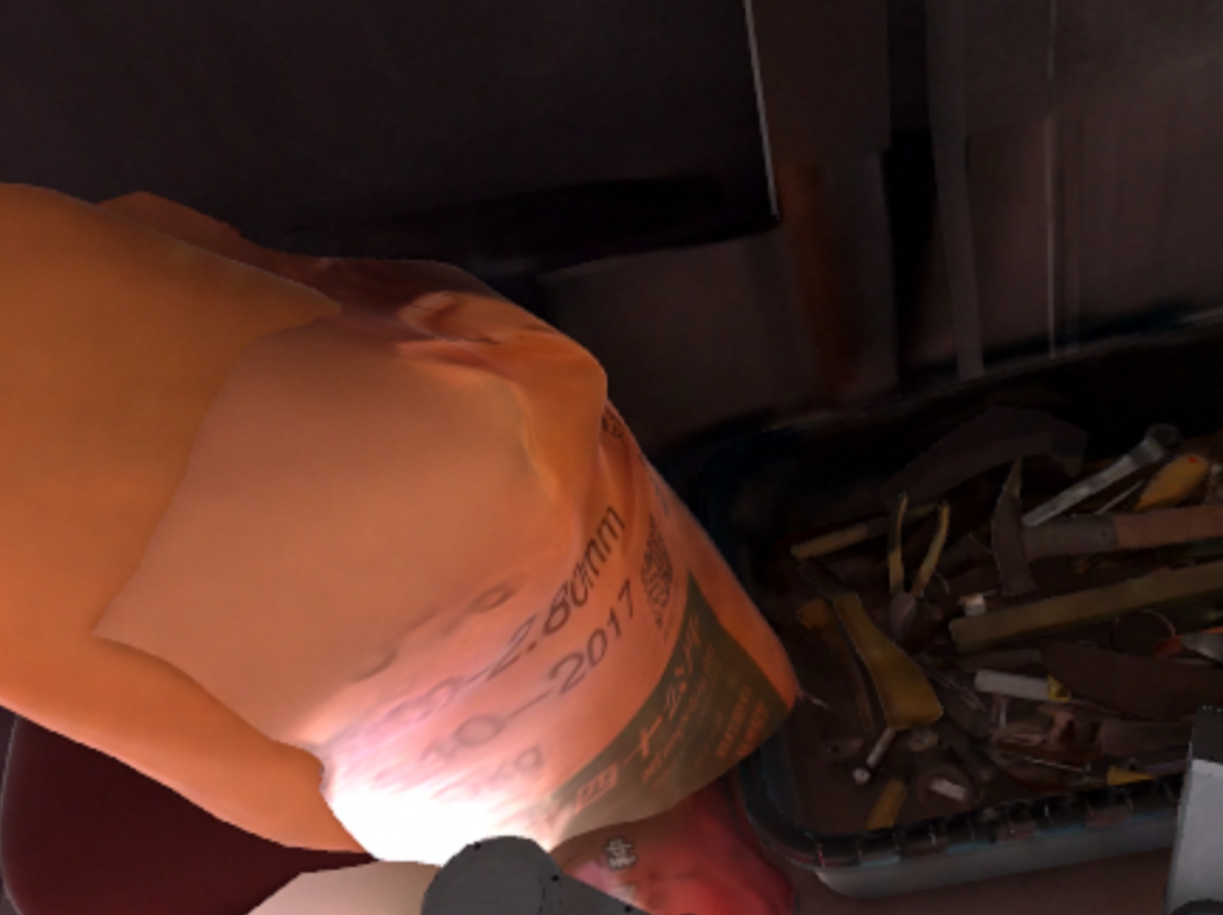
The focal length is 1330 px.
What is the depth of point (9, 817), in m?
1.141
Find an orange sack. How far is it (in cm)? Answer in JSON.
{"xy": [382, 450], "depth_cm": 71.2}
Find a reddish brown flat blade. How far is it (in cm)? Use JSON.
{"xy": [1173, 701], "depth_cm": 100.8}
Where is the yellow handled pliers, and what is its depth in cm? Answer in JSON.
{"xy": [902, 600], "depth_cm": 114.5}
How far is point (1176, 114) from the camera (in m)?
0.949
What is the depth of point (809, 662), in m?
1.168
